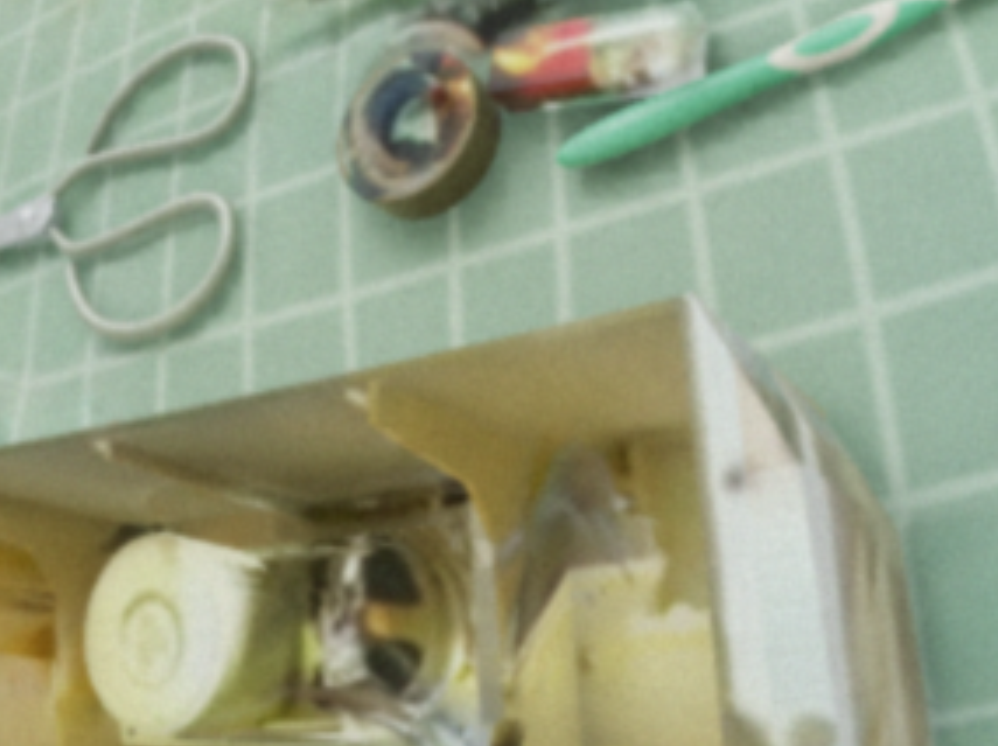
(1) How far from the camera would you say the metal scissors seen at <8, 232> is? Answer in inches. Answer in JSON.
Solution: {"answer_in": 18.8}
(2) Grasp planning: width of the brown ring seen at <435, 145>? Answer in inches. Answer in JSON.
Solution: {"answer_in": 2.2}
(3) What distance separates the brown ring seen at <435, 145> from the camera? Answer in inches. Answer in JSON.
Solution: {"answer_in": 15.1}
